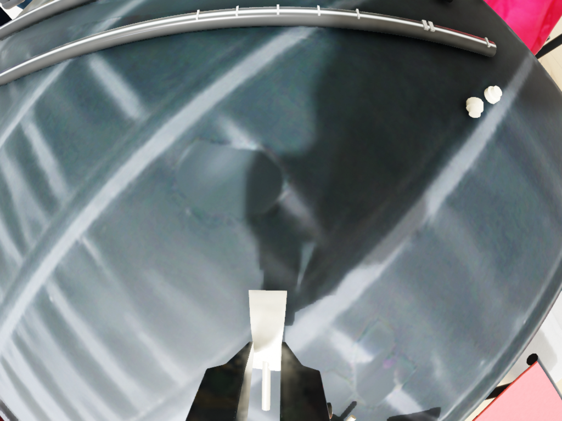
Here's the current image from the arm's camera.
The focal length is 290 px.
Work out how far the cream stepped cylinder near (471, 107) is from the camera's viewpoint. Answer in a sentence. The range from the camera to the cream stepped cylinder near (471, 107) is 0.143 m.
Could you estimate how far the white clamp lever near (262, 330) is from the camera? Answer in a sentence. The white clamp lever near (262, 330) appears at a camera distance of 0.110 m.
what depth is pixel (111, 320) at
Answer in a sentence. By my estimate, pixel (111, 320) is 0.136 m from the camera.
